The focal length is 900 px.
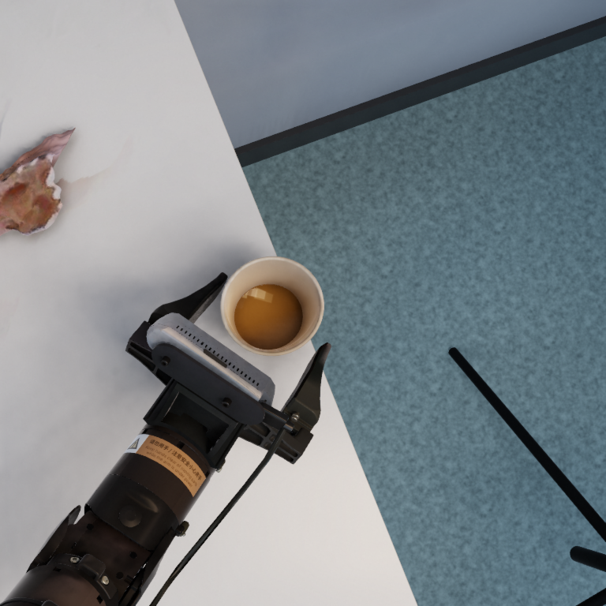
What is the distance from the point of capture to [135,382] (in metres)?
0.72

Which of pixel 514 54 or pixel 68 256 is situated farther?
pixel 514 54

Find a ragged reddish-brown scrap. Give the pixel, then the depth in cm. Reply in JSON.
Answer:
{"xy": [36, 200], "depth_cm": 71.7}

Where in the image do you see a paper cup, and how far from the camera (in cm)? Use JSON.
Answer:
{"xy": [249, 308], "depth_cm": 72.0}

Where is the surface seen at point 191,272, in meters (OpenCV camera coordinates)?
(-0.092, -0.025, 0.740)

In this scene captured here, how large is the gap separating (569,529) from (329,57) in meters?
0.86

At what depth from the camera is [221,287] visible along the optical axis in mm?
680

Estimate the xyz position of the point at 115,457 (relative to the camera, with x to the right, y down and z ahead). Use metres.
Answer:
(-0.148, 0.122, 0.714)

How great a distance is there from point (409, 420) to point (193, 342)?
3.245 feet

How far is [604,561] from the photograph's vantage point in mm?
1170

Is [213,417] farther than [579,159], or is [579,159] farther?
[579,159]

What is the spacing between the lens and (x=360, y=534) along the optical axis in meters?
0.72

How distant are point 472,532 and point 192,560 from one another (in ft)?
2.85

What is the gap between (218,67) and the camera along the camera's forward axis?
3.637 ft

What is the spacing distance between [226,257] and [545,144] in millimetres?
1002

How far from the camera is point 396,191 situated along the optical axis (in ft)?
5.08

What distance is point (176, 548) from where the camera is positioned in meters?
0.71

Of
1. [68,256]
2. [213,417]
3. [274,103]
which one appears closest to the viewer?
[213,417]

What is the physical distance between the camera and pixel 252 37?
1.06 m
